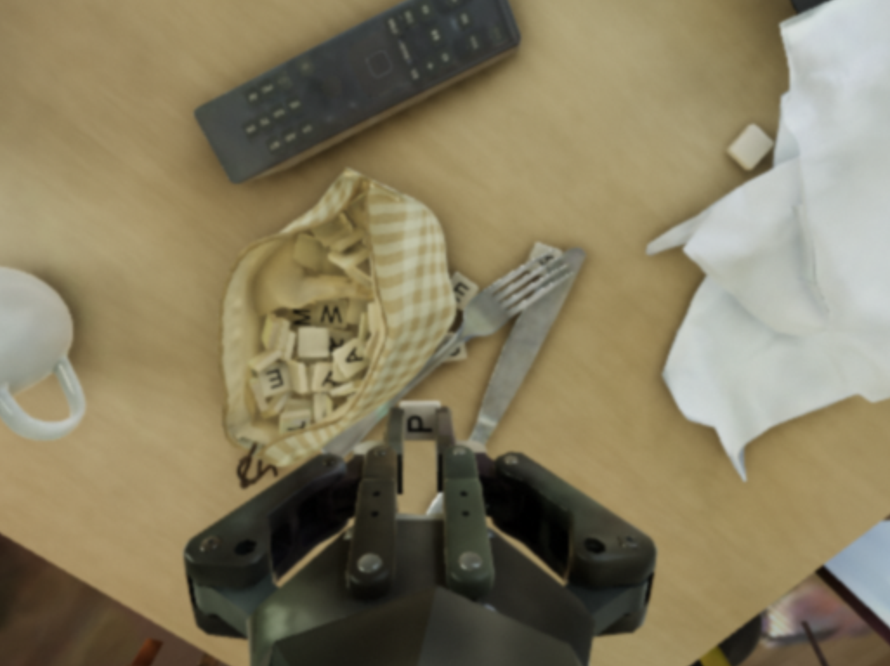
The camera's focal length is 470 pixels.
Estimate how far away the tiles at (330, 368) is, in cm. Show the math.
Actual size ≈ 5.1 cm
Opposite edges: (281, 359), (362, 374)
Size in the image = √((362 - 281)² + (374 - 359)²) = 82 px
Distance = focal length × actual size / size in the image = 470 × 5.1 / 82 = 29.2 cm
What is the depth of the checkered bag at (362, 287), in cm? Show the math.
Actual size ≈ 15.9 cm
Opposite edges: (224, 396), (440, 227)
Size in the image = √((440 - 224)² + (396 - 227)²) = 274 px
Distance = focal length × actual size / size in the image = 470 × 15.9 / 274 = 27.3 cm
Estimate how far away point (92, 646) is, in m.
1.417
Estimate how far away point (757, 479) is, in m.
0.343
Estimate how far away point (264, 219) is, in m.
0.293
